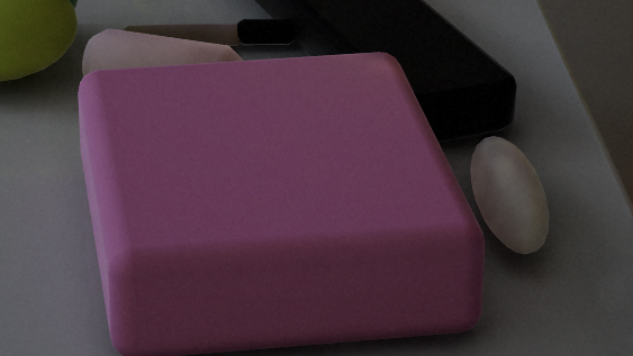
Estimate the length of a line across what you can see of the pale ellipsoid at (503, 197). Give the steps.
Physical size ≈ 1.8 cm
Edges: (480, 209), (539, 180)
Apparent size = √((539 - 480)² + (209 - 180)²) = 66 px
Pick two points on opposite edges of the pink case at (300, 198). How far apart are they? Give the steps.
Physical size ≈ 9.0 cm
Edges: (91, 216), (460, 186)
Apparent size = √((460 - 91)² + (216 - 186)²) = 370 px
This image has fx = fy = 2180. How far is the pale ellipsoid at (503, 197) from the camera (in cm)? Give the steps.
Distance from the camera = focal length × physical size / apparent size = 2180 × 1.8 / 66 = 59.5 cm
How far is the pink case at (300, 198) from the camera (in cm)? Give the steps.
Distance from the camera = focal length × physical size / apparent size = 2180 × 9.0 / 370 = 53.0 cm
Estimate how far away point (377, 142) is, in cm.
55.5
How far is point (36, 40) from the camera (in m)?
0.64
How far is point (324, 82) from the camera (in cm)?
58.7
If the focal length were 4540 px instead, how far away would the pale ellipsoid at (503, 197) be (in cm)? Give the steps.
Distance from the camera = focal length × physical size / apparent size = 4540 × 1.8 / 66 = 123.8 cm
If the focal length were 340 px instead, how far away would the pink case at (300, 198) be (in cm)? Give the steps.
Distance from the camera = focal length × physical size / apparent size = 340 × 9.0 / 370 = 8.3 cm
